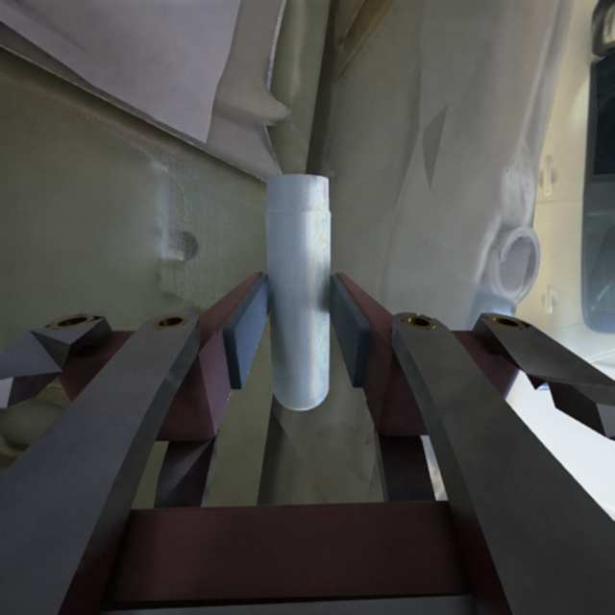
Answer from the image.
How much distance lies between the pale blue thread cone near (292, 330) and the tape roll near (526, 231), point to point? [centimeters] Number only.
16.5
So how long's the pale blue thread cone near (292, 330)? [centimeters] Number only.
11.6
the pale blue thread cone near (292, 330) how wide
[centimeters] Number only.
3.0
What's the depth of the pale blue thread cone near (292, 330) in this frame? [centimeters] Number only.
10.3
